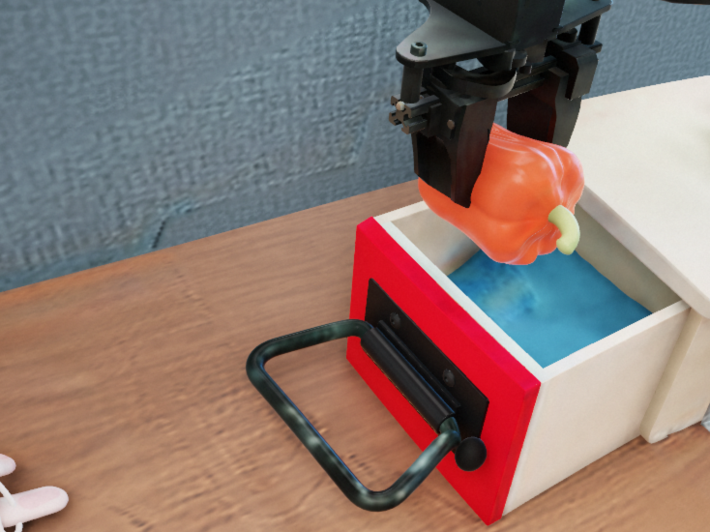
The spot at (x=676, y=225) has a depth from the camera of 39.6 cm.
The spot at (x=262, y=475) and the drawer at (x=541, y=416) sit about 12.8 cm from each other.
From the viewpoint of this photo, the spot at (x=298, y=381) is 45.0 cm away.
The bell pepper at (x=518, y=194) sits 33.3 cm from the camera.
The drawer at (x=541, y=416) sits 35.8 cm from the camera.
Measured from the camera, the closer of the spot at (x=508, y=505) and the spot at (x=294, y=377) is the spot at (x=508, y=505).
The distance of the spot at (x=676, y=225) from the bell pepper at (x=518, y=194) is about 10.3 cm.
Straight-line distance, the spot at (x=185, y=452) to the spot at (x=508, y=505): 14.4 cm.
